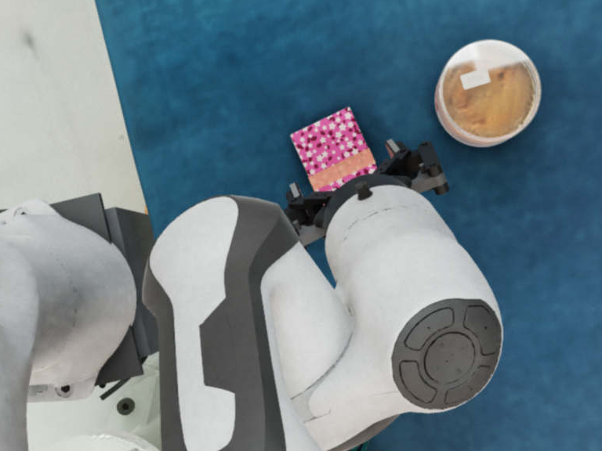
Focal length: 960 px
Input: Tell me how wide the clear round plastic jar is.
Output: 9.5 cm
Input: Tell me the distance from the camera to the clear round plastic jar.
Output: 82.3 cm
